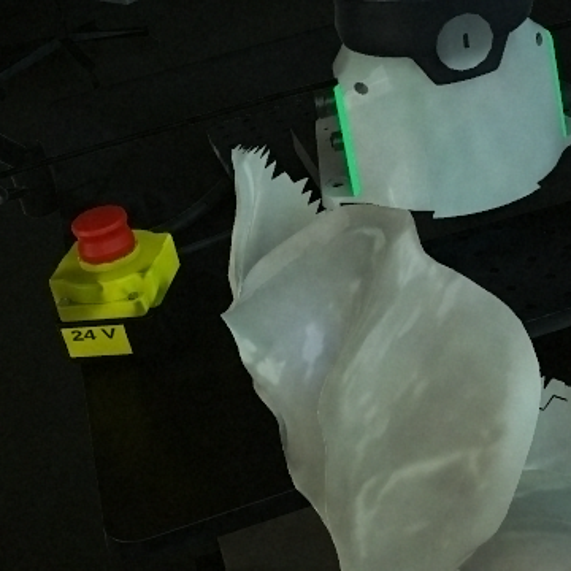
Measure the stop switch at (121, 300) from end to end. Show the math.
Actual size ≈ 10.1 cm
Edge pixels: (116, 206), (125, 359)
Size in pixels = sqrt((125 - 116)^2 + (359 - 206)^2) = 153 px
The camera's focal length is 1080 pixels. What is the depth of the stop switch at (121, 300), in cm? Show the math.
Depth = focal length * actual size / size in pixels = 1080 * 10.1 / 153 = 71.3 cm
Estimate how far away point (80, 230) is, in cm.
69.0
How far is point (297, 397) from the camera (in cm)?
36.1
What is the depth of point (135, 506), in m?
0.58
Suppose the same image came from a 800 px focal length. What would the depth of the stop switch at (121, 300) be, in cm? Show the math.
Depth = focal length * actual size / size in pixels = 800 * 10.1 / 153 = 52.8 cm
